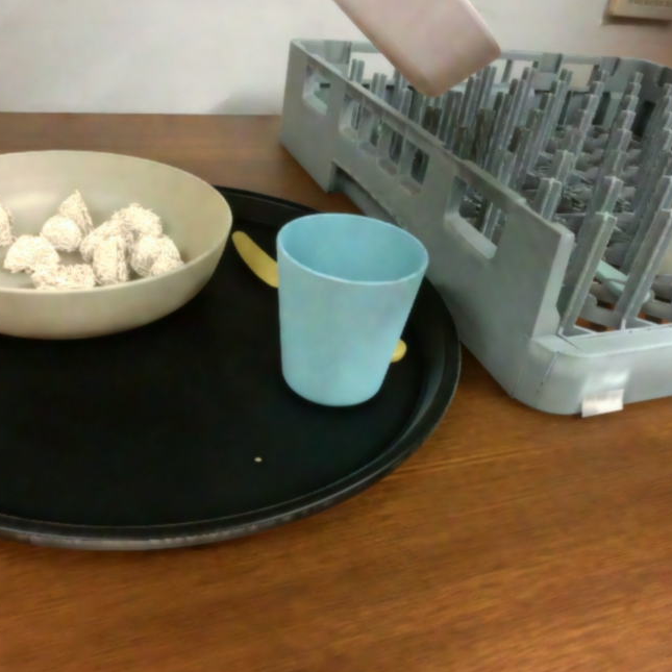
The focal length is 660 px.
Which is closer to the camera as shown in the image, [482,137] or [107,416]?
[107,416]

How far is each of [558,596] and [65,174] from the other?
428 millimetres

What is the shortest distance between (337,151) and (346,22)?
0.277 metres

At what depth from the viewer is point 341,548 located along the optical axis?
11.23 inches

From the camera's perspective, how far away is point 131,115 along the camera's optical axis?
2.423ft

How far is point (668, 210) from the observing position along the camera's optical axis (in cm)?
41.5

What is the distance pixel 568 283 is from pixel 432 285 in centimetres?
8.5

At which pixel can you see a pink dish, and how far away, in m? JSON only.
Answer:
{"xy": [422, 4], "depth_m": 0.356}

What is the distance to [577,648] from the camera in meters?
0.261

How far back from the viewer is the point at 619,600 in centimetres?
28.3

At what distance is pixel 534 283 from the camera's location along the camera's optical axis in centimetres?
36.6

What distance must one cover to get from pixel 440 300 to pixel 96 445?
0.759ft

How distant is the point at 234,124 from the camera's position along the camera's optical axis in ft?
2.488

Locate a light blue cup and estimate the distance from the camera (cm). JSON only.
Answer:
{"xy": [350, 267], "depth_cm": 37.4}

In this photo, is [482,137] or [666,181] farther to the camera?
[482,137]

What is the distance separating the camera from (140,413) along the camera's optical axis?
1.090 ft

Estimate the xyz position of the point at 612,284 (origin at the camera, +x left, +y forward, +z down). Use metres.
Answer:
(-0.200, 0.483, -0.037)

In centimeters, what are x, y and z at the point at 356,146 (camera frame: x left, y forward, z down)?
(-1.7, 55.5, -15.9)

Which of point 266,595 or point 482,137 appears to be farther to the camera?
point 482,137
